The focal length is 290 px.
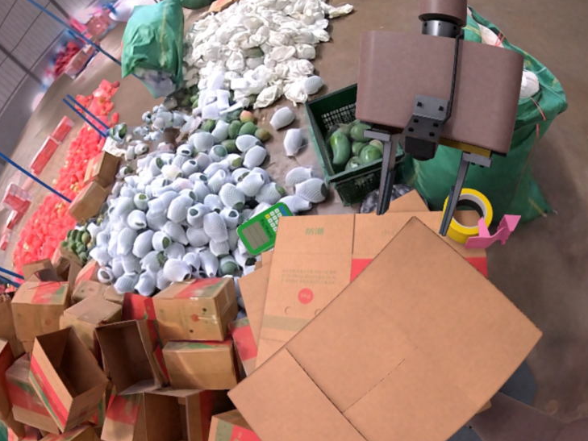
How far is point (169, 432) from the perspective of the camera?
100.3cm

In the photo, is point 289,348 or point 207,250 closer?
point 289,348

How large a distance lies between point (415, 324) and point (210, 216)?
1359mm

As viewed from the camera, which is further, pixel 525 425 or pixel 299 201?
pixel 299 201

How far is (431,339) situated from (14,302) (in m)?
1.677

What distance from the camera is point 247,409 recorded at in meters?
0.285

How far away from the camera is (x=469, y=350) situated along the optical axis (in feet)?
0.761

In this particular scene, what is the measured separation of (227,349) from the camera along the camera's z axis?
1074mm

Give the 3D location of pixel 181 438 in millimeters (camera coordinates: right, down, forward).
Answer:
(-533, 1056, 1072)

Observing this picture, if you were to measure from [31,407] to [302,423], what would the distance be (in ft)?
5.230

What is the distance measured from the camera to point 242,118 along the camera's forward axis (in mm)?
2016

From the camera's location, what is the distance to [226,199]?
64.17 inches

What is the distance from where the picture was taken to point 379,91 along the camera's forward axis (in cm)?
22.6

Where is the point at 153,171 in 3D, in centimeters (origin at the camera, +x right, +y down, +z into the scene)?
(-94.6, -33.0, 181.1)

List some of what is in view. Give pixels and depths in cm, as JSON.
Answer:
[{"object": "pink tape dispenser", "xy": [477, 237], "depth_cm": 49.4}]

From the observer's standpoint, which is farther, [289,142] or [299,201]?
[289,142]

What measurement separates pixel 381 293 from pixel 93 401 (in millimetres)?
1219

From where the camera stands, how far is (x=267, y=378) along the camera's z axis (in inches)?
11.50
